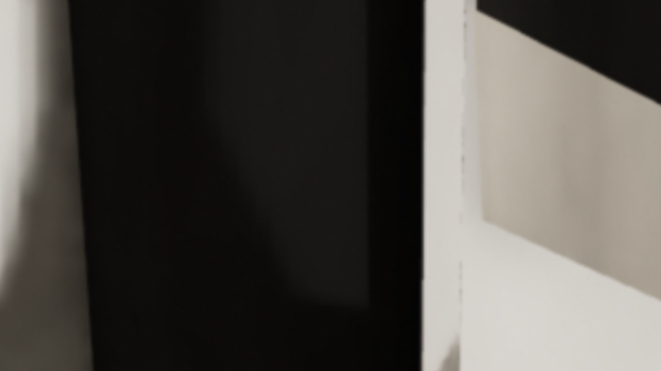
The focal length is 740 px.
### Depth of the spot at 467,174 from the viewer (centimetres)? Digits only.
15.1

### how far apart the spot at 310,160 and the spot at 274,24
Measure in centimetres. Digits only.
2.0

### Let me know the depth of the spot at 98,94. Measure in centimetres. Digits only.
12.4

### Find the depth of the spot at 378,329. Measure in centimetres. Digits only.
10.4

